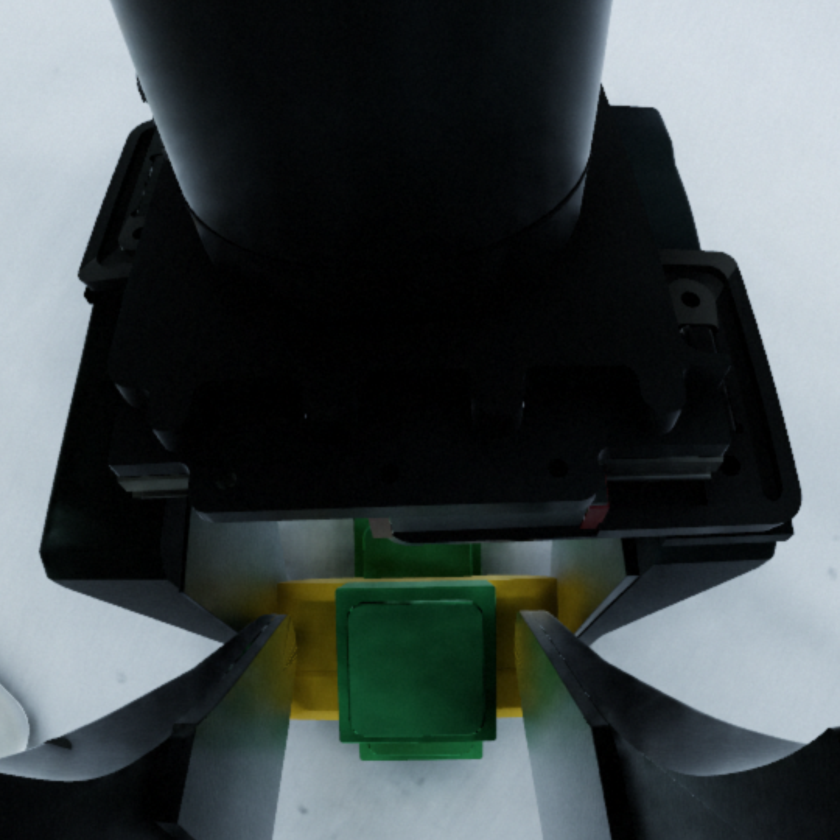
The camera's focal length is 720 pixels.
Edge to edge, how wide is the green toy brick at x=433, y=669?
(A) 0.020 m
(B) 0.032 m
(C) 0.050 m
(D) 0.080 m
=> (B) 0.032 m
